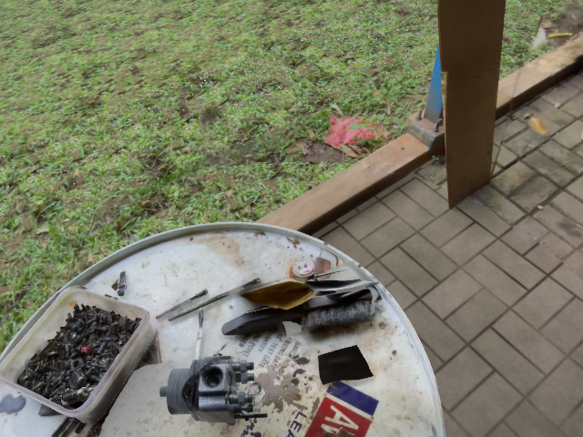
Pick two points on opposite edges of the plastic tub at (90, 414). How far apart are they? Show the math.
True size ≈ 14.4 cm
Edge pixels: (36, 321), (126, 379)
Size in pixels = √((126 − 36)² + (379 − 321)²) = 107 px
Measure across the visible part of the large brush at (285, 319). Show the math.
True size ≈ 21.2 cm
Edge pixels: (221, 332), (371, 302)
Size in pixels = √((371 − 221)² + (332 − 302)²) = 153 px
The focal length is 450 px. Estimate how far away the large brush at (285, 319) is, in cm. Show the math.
Depth = focal length × true size / size in pixels = 450 × 21.2 / 153 = 62.4 cm
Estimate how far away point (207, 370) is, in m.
0.51
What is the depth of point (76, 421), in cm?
56.7
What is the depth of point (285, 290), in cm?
65.5
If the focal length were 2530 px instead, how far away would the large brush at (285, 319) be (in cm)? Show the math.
Depth = focal length × true size / size in pixels = 2530 × 21.2 / 153 = 350.6 cm
